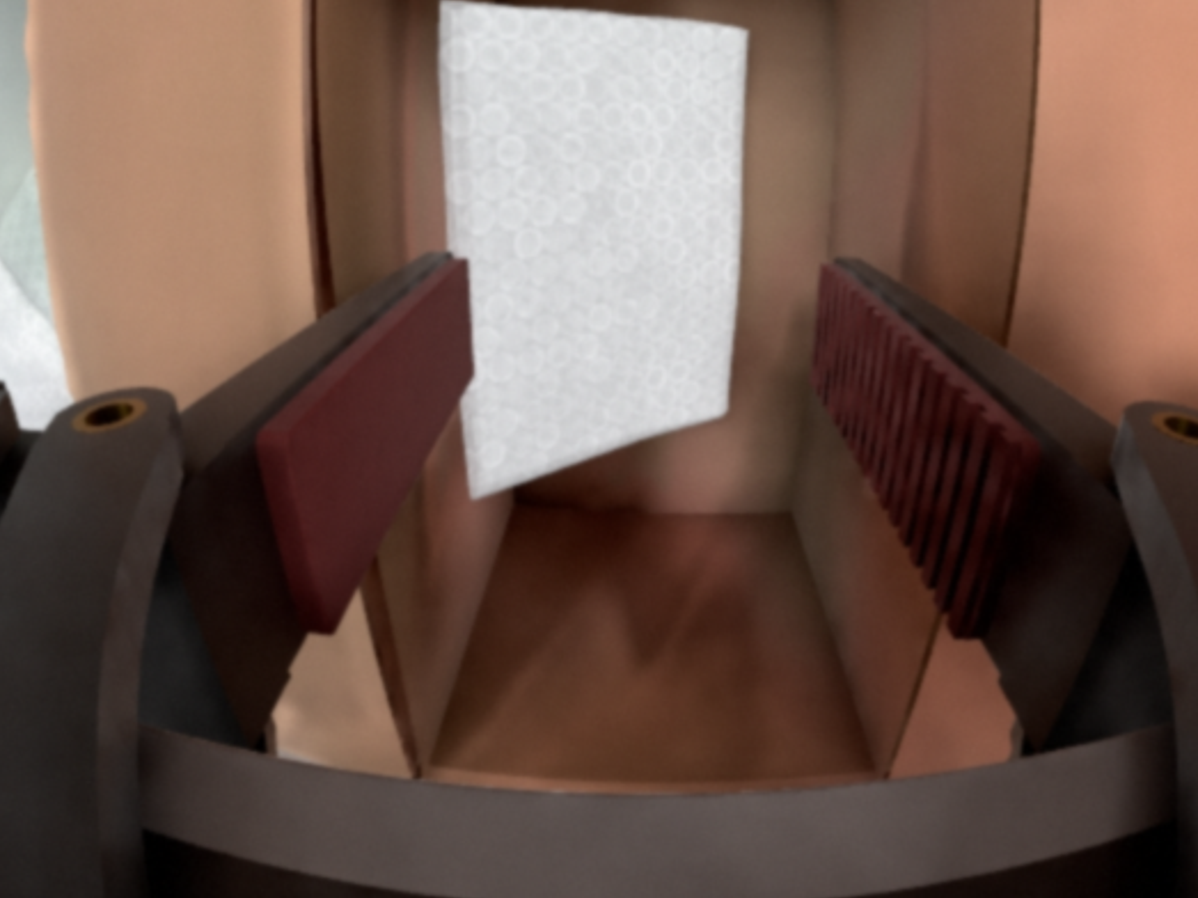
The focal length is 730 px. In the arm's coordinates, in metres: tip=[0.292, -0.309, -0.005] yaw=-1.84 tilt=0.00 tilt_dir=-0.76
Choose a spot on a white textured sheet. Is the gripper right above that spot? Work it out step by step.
White textured sheet: at (628, 136)
Spot straight below the gripper: (640, 231)
Offset right in the image ≈ -0.004 m
Offset up in the image ≈ 0.027 m
Image right, in the arm's axes = (cos(yaw), sin(yaw)) = (cos(-1.84), sin(-1.84)) = (-0.266, -0.964)
Image up, in the arm's axes = (-sin(yaw), cos(yaw)) = (0.964, -0.266)
Move = offset right × image right + offset up × image up = -0.004 × (-0.266, -0.964) + 0.027 × (0.964, -0.266) = (0.027, -0.003) m
Goal = tip + move = (0.292, -0.309) + (0.027, -0.003) = (0.319, -0.312) m
Length of the move = √(0.027² + (-0.003)²) = 0.027 m
Lined up (within 0.02 m)? 0.027 ≥ 0.02, so no
